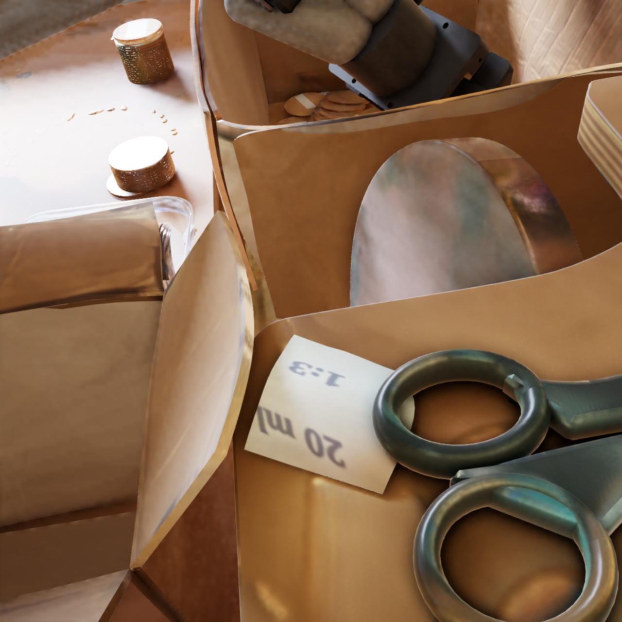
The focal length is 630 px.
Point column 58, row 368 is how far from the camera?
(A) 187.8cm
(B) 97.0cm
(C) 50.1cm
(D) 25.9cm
D
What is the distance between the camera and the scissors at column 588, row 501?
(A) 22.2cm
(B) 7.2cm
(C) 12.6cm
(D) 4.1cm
C
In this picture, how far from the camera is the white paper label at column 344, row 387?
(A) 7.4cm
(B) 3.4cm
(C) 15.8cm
C
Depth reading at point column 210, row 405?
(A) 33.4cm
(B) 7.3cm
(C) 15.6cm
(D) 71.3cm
C
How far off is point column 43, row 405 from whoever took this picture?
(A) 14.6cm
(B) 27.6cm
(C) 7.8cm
B
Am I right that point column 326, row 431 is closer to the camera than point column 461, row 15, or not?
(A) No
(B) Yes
B
